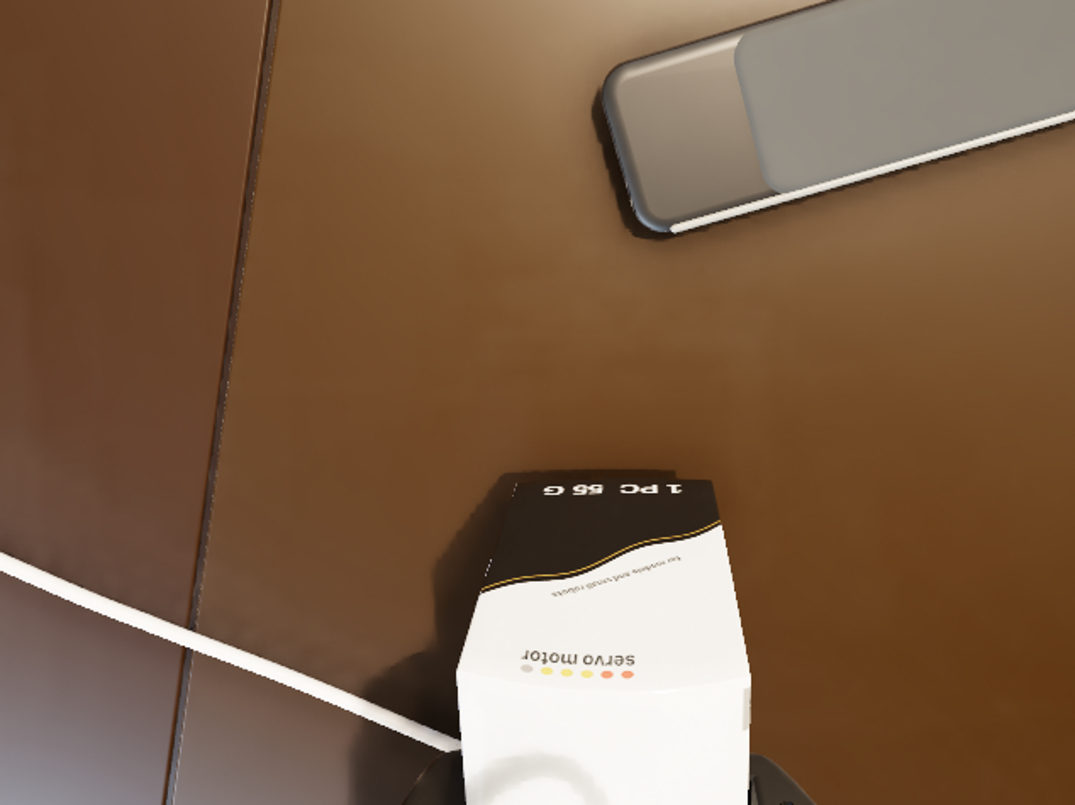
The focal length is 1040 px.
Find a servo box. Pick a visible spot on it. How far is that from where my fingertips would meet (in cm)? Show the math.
Where the fingertips would meet: pixel (625, 760), depth ≈ 15.8 cm
Servo box: pixel (604, 570), depth ≈ 15.5 cm
Ahead = object depth - fingertip depth = 15.5 - 15.8 = -0.3 cm
Right of the fingertips ≈ -0.3 cm
Down from the fingertips ≈ -2.9 cm
Distance = √(ahead² + right² + down²) = √((-0.3)² + (-0.3)² + (-2.9)²) = 2.9 cm
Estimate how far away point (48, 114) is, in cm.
19.3
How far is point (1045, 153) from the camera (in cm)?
19.5
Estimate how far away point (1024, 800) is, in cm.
23.6
